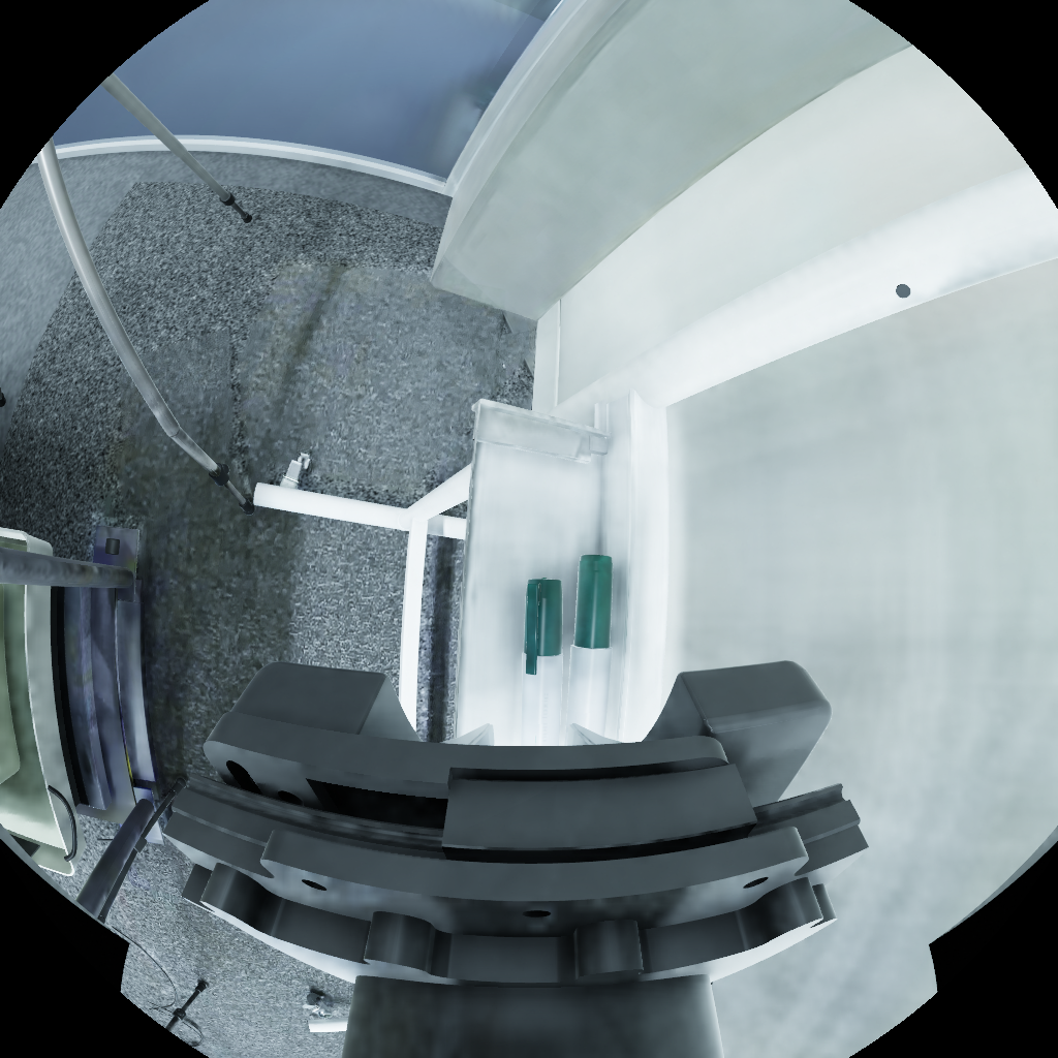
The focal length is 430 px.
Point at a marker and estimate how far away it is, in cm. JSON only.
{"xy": [539, 702], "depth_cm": 16.8}
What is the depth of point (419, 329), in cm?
87.6
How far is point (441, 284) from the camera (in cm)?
89.3
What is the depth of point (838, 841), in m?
0.028
